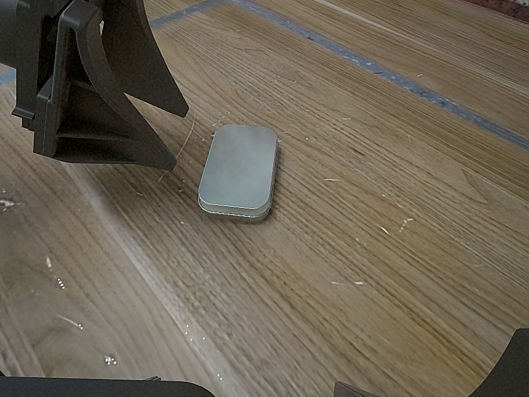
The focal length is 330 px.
Should the hand be moved left or right to match up with the small tin can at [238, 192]?
Looks like left.

distance gripper fingertips→point [171, 221]?
My estimate: 16.1 cm.

What distance along the pointing axis separates the jaws from the small tin can?
Estimated 14.4 cm.

Left/right offset of point [337, 85] with respect to the end effector?
My estimate is 9.7 cm right.

Quick one: in the hand's frame, is the small tin can up or down from the tool line, and how far?
3.7 cm up relative to the gripper axis.

In this wrist-cam shot, should you move up or down to point straight at point [337, 85]?
That's a move up.

